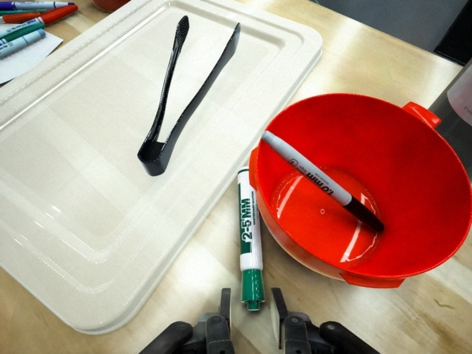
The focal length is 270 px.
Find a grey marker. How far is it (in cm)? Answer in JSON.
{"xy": [319, 180], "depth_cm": 19.8}
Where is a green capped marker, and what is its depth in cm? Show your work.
Position in the image: (248, 227)
Edges: (238, 219), (259, 218)
Size in pixels = √((259 - 238)² + (219 - 218)²) = 21 px
Physical size ≈ 1.7 cm
Distance from the camera = focal length · physical size / size in pixels = 270 · 1.7 / 21 = 21.9 cm
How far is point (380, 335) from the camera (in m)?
0.20
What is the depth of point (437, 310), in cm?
20.9
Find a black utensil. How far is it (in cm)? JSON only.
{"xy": [154, 151], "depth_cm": 25.3}
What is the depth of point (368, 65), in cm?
34.8
